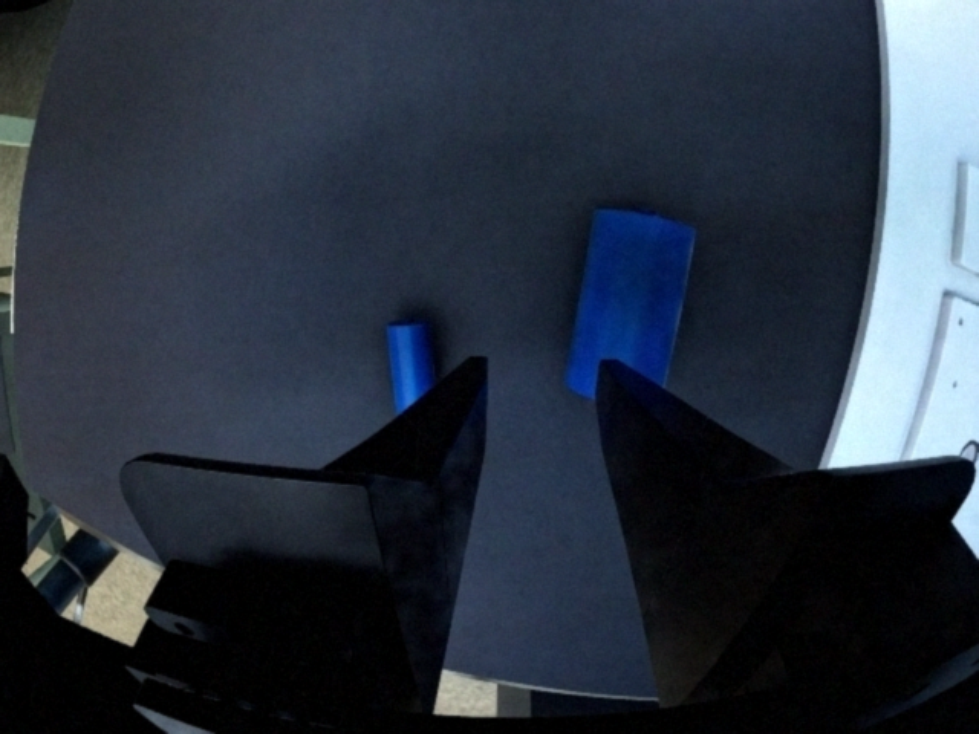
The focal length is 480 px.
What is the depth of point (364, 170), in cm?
15.8
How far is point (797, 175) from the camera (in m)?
0.152
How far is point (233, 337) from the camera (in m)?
0.175
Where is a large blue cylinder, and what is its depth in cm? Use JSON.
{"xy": [638, 282], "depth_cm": 13.3}
